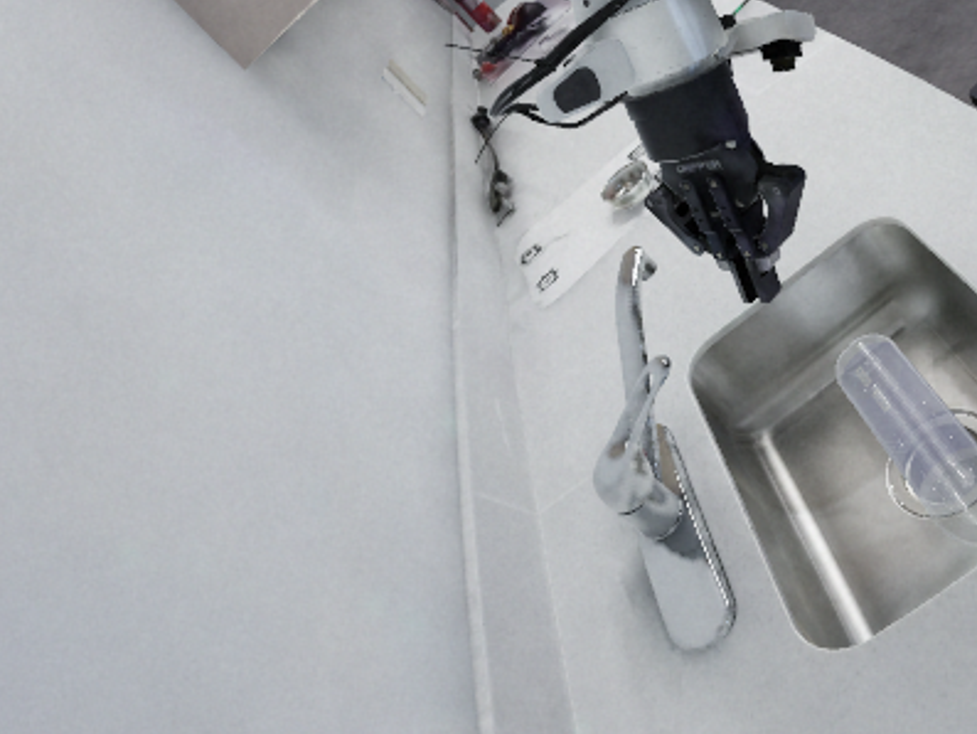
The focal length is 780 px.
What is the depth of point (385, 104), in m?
1.32
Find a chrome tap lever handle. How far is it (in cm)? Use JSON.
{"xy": [633, 471], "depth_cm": 58.7}
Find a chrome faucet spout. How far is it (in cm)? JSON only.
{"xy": [626, 304], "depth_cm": 67.0}
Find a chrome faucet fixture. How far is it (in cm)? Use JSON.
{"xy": [690, 614], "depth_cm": 56.5}
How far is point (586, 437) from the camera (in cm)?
81.2
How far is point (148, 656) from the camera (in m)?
0.32
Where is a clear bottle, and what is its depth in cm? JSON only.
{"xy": [889, 385], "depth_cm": 69.6}
